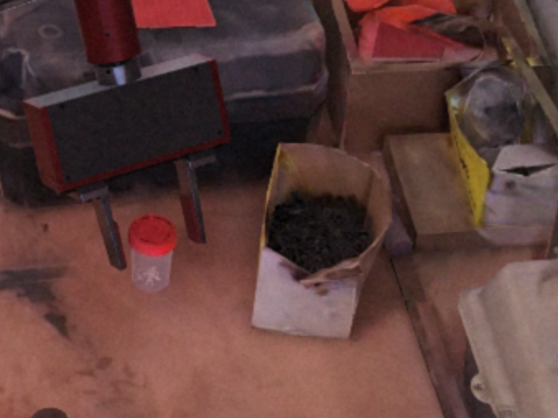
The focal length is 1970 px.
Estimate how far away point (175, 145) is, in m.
1.681
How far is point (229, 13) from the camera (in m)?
1.844
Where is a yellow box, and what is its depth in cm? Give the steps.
Pixel: (525, 140)
Opposite edges: (496, 66), (535, 223)
Span in the image = √((535 - 496)² + (223 - 66)²) = 162 px
Physical span ≈ 16.8 cm
Depth = focal length × physical span / span in the image = 1970 × 16.8 / 162 = 204.3 cm
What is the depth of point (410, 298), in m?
1.855
